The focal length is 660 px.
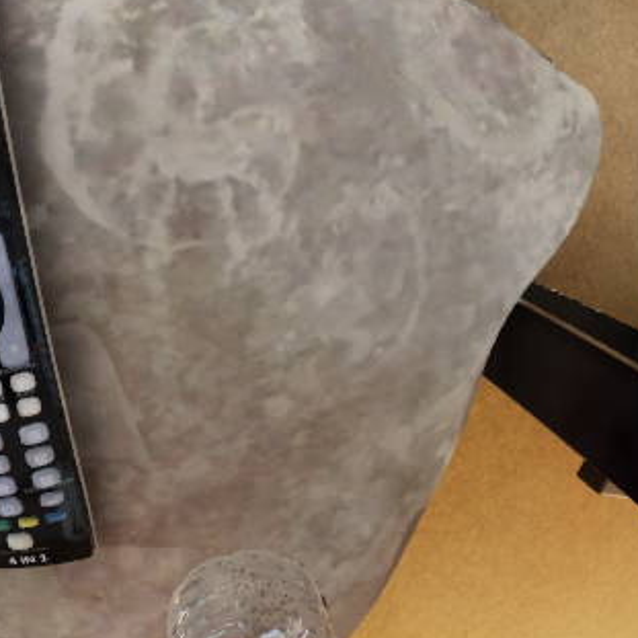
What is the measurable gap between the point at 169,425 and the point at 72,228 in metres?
0.079

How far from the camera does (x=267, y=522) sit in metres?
0.256

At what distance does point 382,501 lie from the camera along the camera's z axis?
10.64 inches

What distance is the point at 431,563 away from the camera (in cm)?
107.2

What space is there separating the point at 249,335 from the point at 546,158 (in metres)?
0.132

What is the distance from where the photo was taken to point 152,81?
0.613 ft

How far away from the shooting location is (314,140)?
0.688 ft

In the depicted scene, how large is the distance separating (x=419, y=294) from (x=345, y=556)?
0.389ft

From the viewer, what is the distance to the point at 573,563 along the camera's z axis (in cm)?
121.4

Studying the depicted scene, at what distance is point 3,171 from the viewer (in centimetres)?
15.9

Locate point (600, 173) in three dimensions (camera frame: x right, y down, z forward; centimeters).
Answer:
(43.3, -20.2, 92.0)

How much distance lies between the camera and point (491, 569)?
113.1cm

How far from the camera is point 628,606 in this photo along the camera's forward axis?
1.369 metres

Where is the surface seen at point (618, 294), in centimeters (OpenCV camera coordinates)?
(49.4, -2.9, 100.7)

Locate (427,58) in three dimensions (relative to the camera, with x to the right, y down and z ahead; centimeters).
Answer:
(4.1, -8.7, 21.3)
